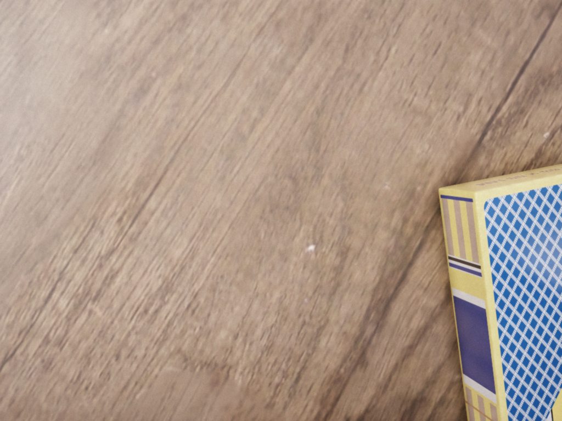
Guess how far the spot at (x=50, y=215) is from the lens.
150 mm

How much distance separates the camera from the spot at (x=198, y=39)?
155 mm

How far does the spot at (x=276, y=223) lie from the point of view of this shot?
165 mm

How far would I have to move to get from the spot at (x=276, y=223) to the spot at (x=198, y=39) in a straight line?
53 mm

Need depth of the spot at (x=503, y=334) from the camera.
164 mm

